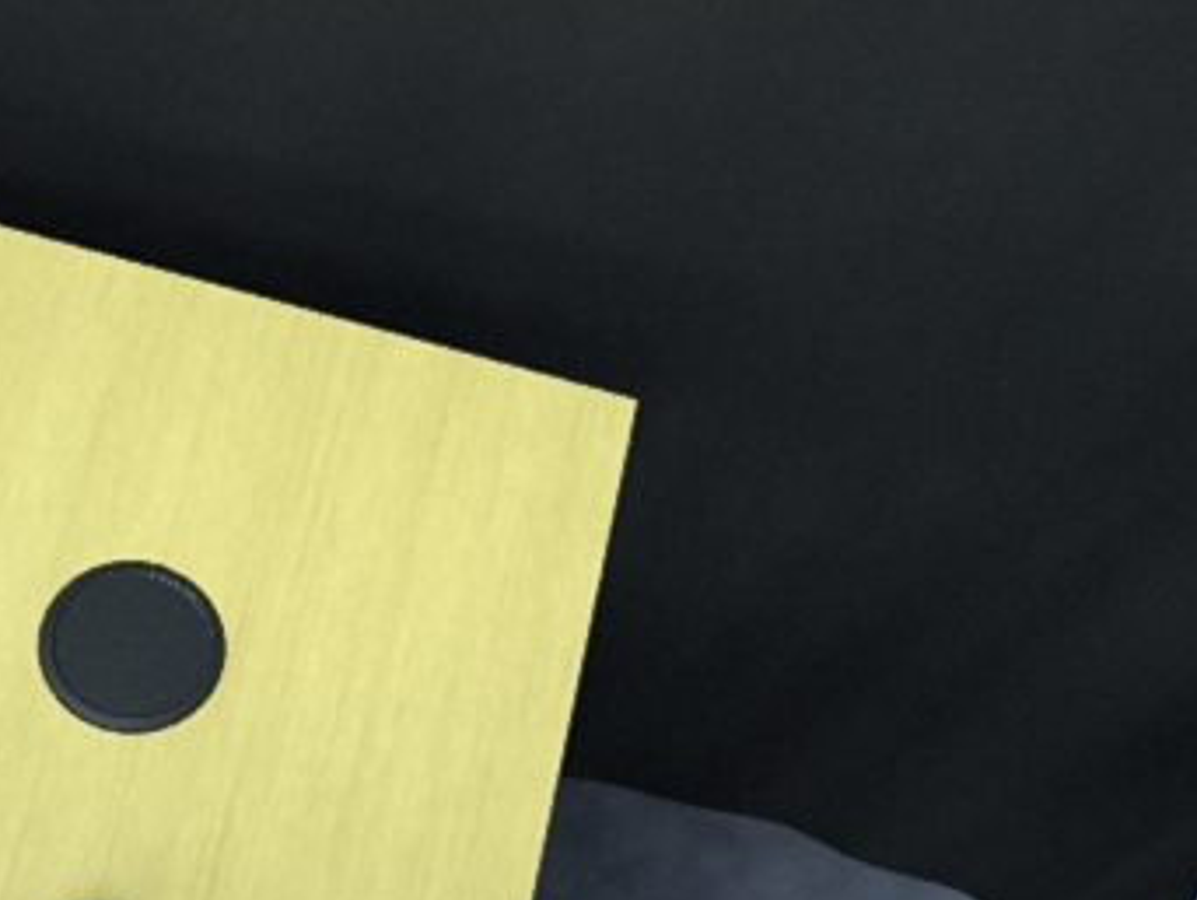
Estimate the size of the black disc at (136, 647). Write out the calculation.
Actual size ≈ 6.1 cm
Edge pixels: (39, 647), (227, 647)
Apparent size = 227 − 39 = 188 px
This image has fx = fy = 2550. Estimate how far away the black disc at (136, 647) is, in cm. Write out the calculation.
Distance from the camera = focal length × actual size ÷ apparent size = 2550 × 6.1 ÷ 188 = 82.7 cm
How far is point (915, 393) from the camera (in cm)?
113.0
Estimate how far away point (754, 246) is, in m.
1.042
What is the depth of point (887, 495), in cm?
122.1
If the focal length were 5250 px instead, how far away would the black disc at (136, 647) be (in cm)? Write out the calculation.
Distance from the camera = focal length × actual size ÷ apparent size = 5250 × 6.1 ÷ 188 = 170.3 cm
